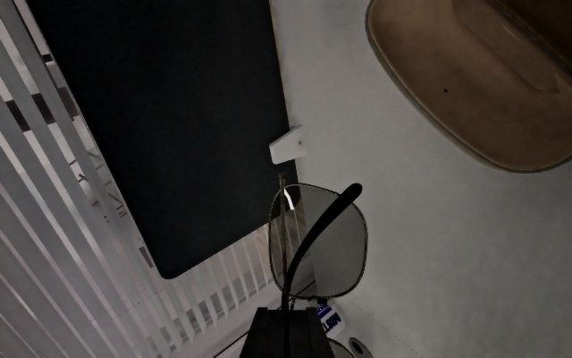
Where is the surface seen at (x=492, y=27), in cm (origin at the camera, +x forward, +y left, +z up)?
(22.3, -13.9, 10.2)

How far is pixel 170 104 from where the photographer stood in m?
0.365

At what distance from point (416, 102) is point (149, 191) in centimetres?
30.1

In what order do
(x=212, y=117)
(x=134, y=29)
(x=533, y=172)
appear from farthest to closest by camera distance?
(x=212, y=117), (x=134, y=29), (x=533, y=172)

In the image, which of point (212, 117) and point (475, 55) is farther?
point (212, 117)

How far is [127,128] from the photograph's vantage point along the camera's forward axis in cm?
34.6

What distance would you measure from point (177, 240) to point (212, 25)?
0.858ft

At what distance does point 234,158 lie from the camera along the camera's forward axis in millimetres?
439

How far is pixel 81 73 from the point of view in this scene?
1.008 feet

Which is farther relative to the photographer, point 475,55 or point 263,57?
point 263,57

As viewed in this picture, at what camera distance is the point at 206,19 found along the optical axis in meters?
0.360

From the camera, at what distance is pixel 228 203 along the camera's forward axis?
1.495ft

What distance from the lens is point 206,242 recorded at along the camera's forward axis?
454mm

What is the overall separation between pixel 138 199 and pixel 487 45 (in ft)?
1.184

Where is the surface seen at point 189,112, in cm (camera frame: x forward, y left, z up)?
(38.2, 11.1, 7.7)

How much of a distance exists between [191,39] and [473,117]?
0.286m

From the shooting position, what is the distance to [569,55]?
0.665 ft
